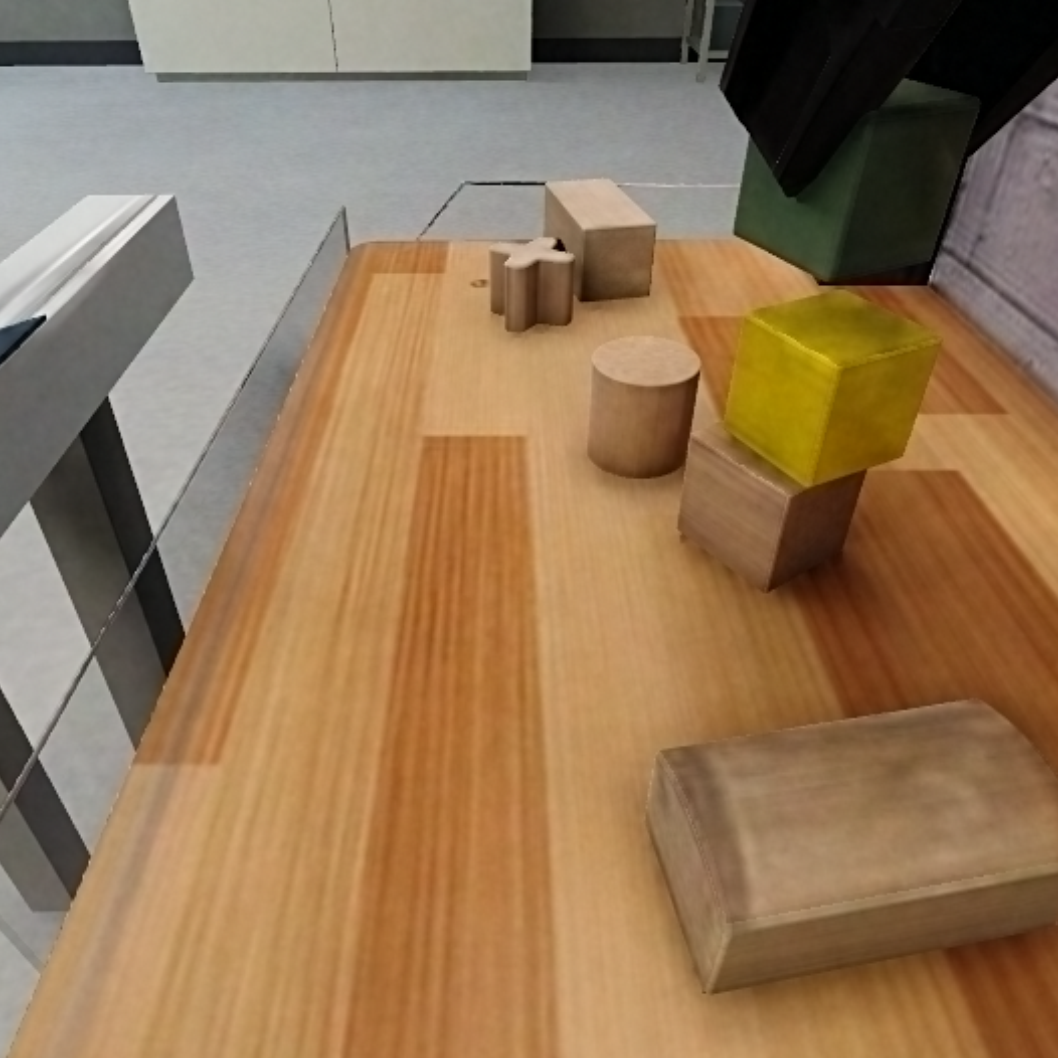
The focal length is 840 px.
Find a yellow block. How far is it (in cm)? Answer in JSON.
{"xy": [829, 399], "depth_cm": 16.1}
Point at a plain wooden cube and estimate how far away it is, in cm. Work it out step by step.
Location: (737, 507)
Endpoints: (682, 486), (844, 541)
Size in pixels = √((844 − 682)² + (541 − 486)²) = 171 px
Physical size ≈ 4.0 cm
Distance = focal length × physical size / size in pixels = 840 × 4.0 / 171 = 19.6 cm
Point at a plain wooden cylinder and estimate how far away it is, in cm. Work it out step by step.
Location: (654, 409)
Endpoints: (638, 478), (648, 336)
Size in pixels = √((648 − 638)² + (478 − 336)²) = 142 px
Physical size ≈ 3.9 cm
Distance = focal length × physical size / size in pixels = 840 × 3.9 / 142 = 23.1 cm
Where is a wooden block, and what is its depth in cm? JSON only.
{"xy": [984, 847], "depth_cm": 11.8}
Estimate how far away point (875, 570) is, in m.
0.20
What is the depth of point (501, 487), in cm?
22.4
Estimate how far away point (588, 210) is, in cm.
32.0
